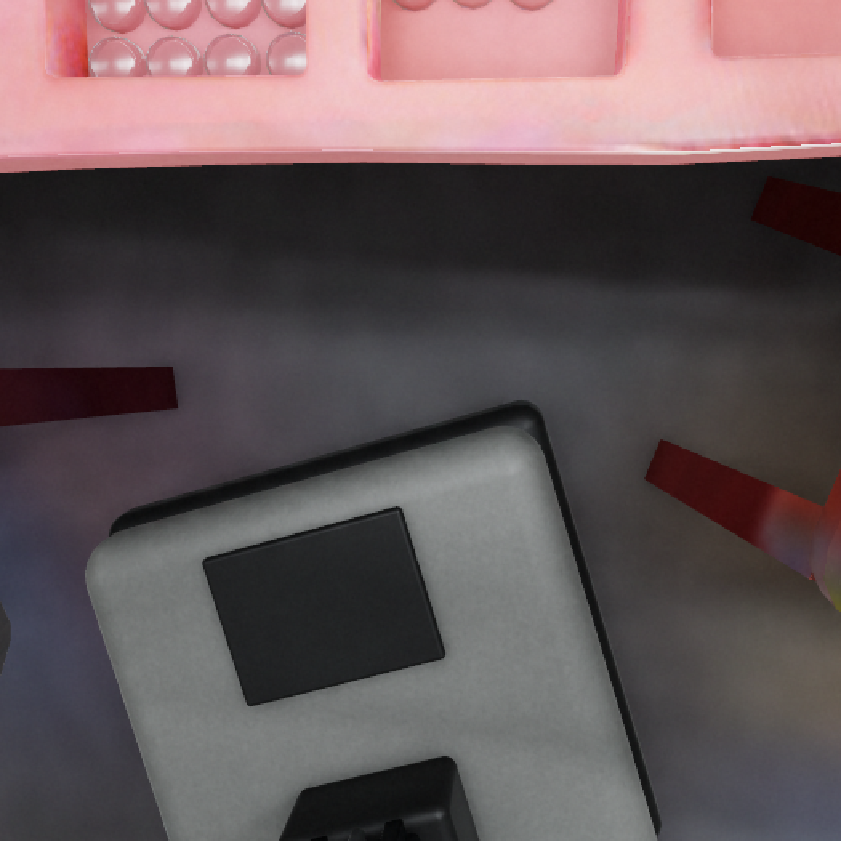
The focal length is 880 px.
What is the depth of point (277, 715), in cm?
83.9
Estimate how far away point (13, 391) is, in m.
0.771
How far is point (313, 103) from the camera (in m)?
0.209
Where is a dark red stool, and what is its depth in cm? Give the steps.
Position in the image: (50, 391)
Edges: (58, 368), (61, 419)
Size in the image = √((61 − 58)² + (419 − 368)²) = 51 px
Physical size ≈ 4.8 cm
Depth = focal length × physical size ÷ size in the image = 880 × 4.8 ÷ 51 = 82.8 cm
